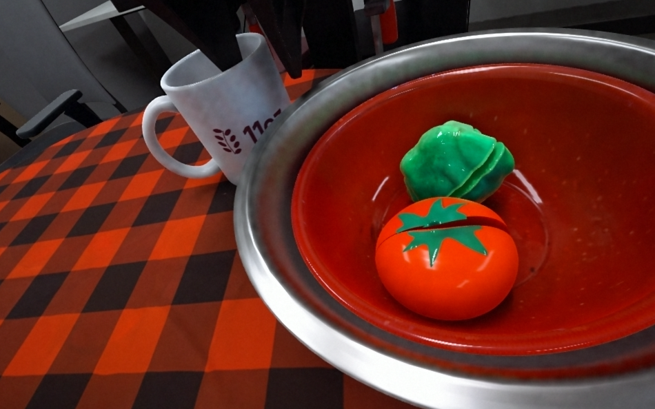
Estimate depth: the spot at pixel (38,389). I need it in cm.
18.2 centimetres
Tell me the distance between the green broccoli located at (423,173) and the spot at pixel (247,41). I need it in cm.
17.7 centimetres
How far into the scene is the spot at pixel (430,57), counting from the camera? I need it in cm.
18.4 centimetres
how far away is the green broccoli located at (423,173) from the camera in this shot
I need it in cm.
15.9 centimetres
please estimate depth for the spot at pixel (404,297)
I need it in cm.
12.4 centimetres
Does the spot at pixel (341,212) fall at a range of less than 10 centimetres from the camera?
no
the depth at the spot at pixel (300,297)? I need it in cm.
9.4 centimetres
What depth would a depth sensor at the camera report for the spot at pixel (42,301)? I need it in cm.
23.3 centimetres
